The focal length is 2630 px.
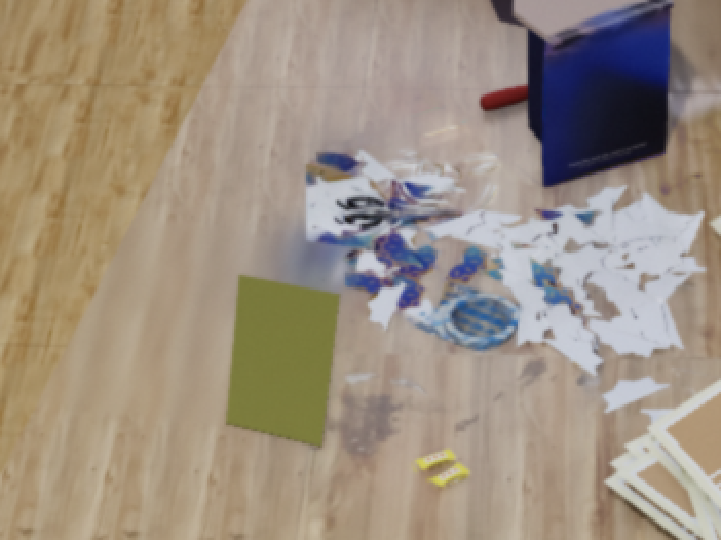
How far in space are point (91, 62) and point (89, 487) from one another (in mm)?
950

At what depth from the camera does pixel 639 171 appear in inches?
146.86

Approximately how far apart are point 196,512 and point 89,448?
0.613 feet

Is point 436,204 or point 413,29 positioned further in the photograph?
point 413,29

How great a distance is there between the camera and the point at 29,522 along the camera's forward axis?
3227mm

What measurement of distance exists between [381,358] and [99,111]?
720 millimetres

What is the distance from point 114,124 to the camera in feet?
12.739

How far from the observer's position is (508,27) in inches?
158.87

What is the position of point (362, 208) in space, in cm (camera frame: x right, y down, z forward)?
(0.3, -8.6, 367.8)

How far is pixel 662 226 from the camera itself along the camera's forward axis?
3625mm

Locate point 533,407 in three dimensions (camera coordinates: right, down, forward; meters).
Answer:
(0.219, 0.175, 3.348)

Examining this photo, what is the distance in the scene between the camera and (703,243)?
359.5cm

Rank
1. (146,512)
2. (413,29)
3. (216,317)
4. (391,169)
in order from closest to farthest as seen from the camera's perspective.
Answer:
(146,512) < (216,317) < (391,169) < (413,29)

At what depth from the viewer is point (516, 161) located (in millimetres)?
3763

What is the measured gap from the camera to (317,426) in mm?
3337

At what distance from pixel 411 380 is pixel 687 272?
425mm

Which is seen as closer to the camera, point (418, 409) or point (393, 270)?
point (418, 409)
